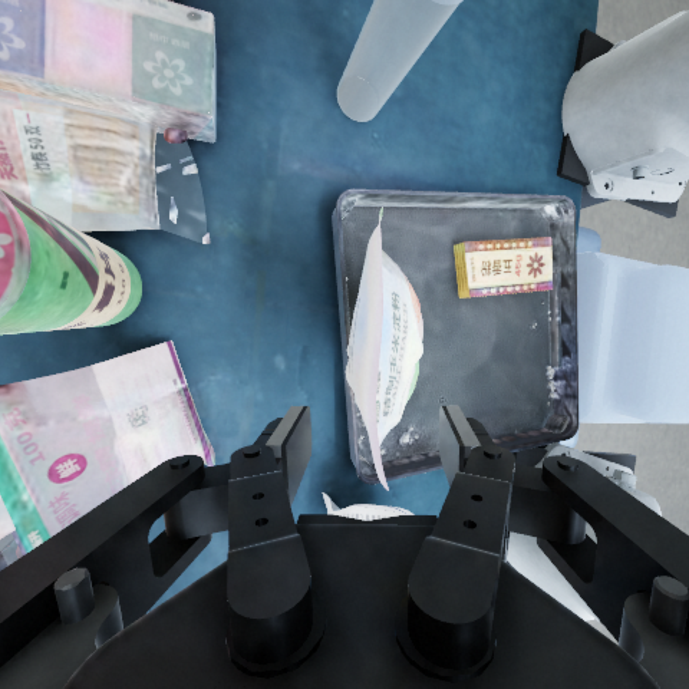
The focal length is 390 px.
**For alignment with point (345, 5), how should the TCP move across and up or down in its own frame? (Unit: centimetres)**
Left 3 centimetres and up 31 centimetres

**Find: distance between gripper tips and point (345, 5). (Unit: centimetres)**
42 centimetres

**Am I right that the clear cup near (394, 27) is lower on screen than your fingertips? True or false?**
False

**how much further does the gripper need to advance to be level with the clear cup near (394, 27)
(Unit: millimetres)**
154 millimetres

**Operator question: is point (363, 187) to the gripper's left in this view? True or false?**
True

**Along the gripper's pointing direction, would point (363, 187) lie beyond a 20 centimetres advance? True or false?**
True

